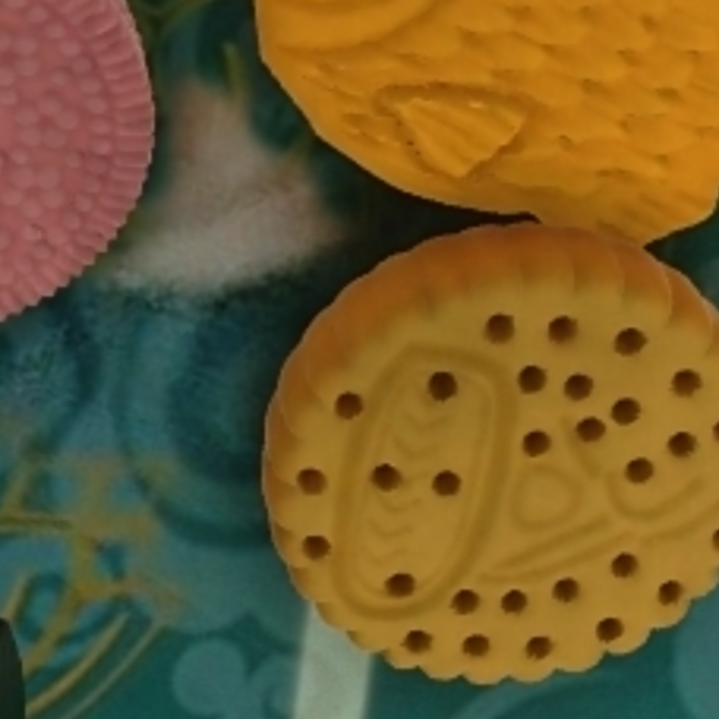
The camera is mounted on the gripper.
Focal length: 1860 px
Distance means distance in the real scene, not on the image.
As the crow flies, pixel (707, 190) to pixel (200, 137) is 5 centimetres.
Pixel (130, 257) appears at a camera distance of 18 centimetres.
Pixel (717, 42) is at a depth of 17 centimetres.
The distance from pixel (294, 458) to pixel (717, 42) is 5 centimetres.
Pixel (707, 190) lies at roughly 17 centimetres from the camera.
Pixel (294, 458) appears at a camera distance of 17 centimetres.
